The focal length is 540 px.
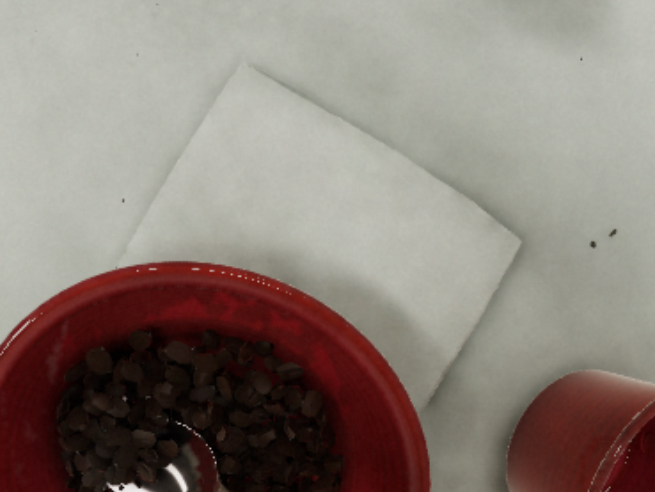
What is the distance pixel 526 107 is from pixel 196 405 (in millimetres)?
198

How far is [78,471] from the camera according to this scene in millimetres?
190

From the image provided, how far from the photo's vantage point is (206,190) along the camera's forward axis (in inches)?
8.55

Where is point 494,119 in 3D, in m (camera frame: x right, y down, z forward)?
(0.077, -0.057, 0.239)

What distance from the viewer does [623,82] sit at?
250mm

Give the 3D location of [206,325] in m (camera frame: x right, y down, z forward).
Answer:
(-0.047, 0.031, 0.207)

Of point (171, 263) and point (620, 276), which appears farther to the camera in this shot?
point (620, 276)

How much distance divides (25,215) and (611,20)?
30.8 cm

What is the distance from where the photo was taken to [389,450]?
178mm

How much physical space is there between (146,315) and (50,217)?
2.74 inches

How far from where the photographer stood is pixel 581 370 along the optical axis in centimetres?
23.6

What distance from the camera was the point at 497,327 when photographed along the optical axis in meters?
0.236

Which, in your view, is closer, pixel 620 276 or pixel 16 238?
pixel 16 238

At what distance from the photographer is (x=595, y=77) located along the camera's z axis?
0.811 feet

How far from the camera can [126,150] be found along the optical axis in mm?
218

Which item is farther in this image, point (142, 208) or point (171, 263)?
point (142, 208)

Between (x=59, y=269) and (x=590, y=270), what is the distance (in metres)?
0.243

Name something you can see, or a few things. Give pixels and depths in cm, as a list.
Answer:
- red mug (576, 476): 17.3 cm
